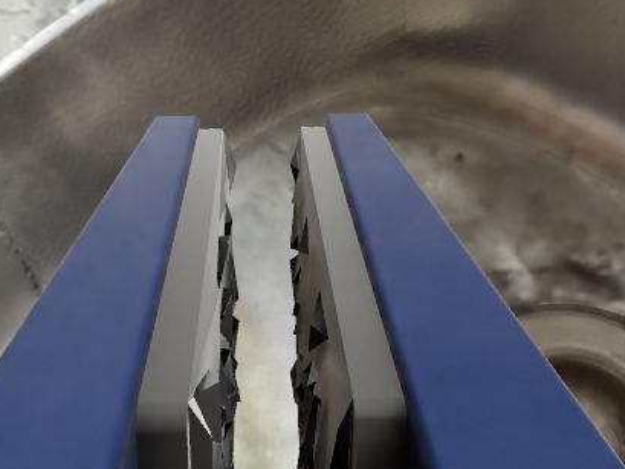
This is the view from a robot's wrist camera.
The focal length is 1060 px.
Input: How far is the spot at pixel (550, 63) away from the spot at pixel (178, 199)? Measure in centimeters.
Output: ~37.8 centimetres
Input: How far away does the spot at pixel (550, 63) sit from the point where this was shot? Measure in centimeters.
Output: Roughly 42.3 centimetres from the viewpoint.
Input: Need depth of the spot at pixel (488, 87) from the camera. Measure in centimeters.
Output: Around 44.2 centimetres.
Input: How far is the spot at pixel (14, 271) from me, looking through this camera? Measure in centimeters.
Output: Its depth is about 37.9 centimetres.
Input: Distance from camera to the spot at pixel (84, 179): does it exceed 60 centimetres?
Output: No
